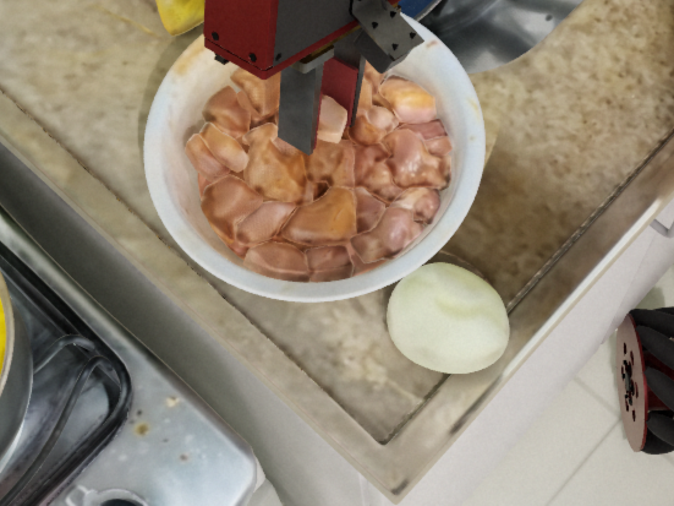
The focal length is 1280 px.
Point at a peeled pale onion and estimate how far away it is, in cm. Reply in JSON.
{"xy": [471, 338], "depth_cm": 75.6}
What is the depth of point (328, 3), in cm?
66.0
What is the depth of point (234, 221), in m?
0.789
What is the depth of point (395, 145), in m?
0.801
